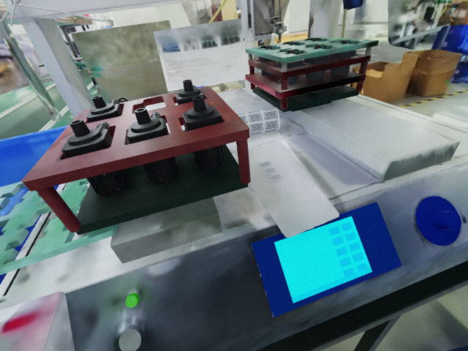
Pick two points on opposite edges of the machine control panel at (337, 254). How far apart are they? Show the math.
Actual size ≈ 18.2 cm
Edges: (261, 280), (391, 237)
Size in pixels = √((391 − 261)² + (280 − 237)²) = 137 px
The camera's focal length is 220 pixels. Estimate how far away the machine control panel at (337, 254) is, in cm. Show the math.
Distance = focal length × actual size / size in pixels = 220 × 18.2 / 137 = 29.2 cm
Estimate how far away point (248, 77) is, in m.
0.54
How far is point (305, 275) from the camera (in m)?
0.27
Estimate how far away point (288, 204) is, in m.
0.30
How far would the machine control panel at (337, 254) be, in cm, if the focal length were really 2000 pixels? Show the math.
Distance = focal length × actual size / size in pixels = 2000 × 18.2 / 137 = 265.7 cm
